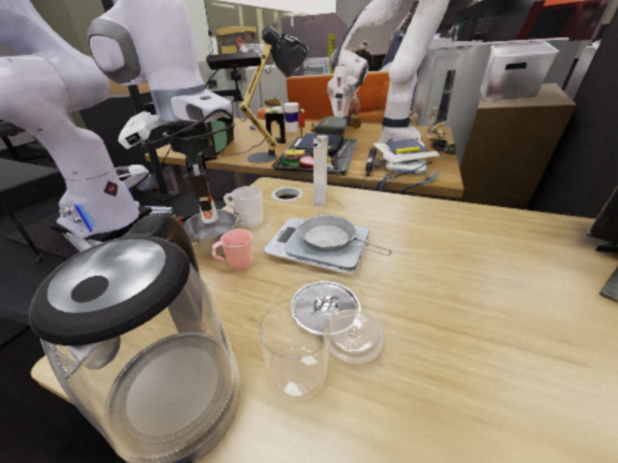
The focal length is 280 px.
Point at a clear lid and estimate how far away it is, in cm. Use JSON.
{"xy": [355, 342], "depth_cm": 40.5}
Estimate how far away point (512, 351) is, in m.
0.410
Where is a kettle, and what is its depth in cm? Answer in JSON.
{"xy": [112, 317], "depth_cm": 20.2}
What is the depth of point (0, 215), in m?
0.940
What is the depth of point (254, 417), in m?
0.354
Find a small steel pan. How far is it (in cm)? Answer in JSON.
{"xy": [341, 229], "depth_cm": 63.5}
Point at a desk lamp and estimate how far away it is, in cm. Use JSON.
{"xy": [290, 54], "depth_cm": 114.7}
